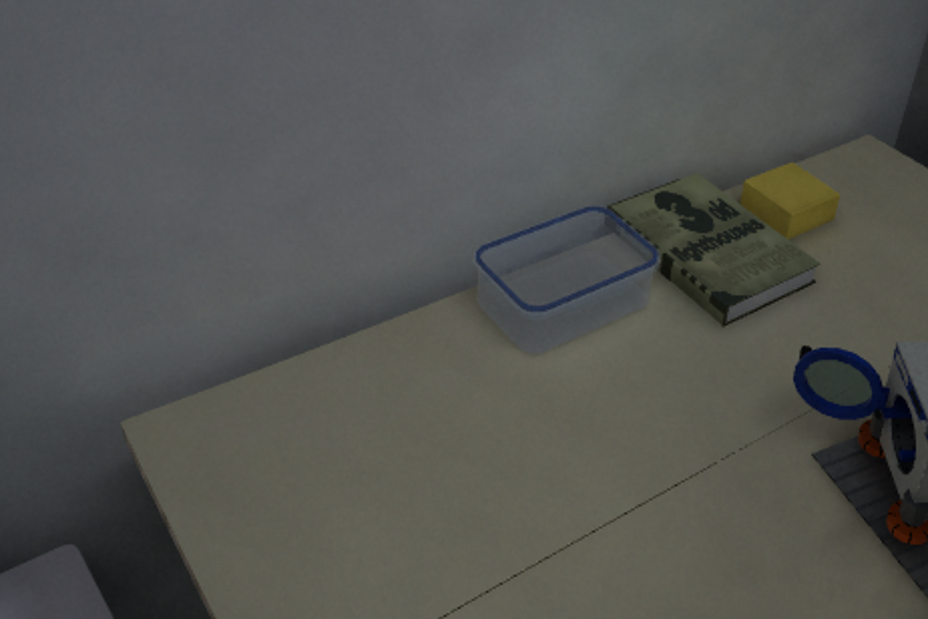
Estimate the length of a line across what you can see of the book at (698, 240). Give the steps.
True span ~ 24.8 cm
Opposite edges: (638, 195), (779, 300)
Span in pixels = sqrt((779 - 638)**2 + (300 - 195)**2) = 176 px
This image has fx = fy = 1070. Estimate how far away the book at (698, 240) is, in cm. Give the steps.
Distance from the camera = focal length * true span / span in pixels = 1070 * 24.8 / 176 = 150.8 cm
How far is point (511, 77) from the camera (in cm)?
128.1
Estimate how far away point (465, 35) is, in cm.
120.9
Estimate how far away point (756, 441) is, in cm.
117.3
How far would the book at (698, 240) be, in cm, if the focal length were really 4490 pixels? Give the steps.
Distance from the camera = focal length * true span / span in pixels = 4490 * 24.8 / 176 = 632.7 cm
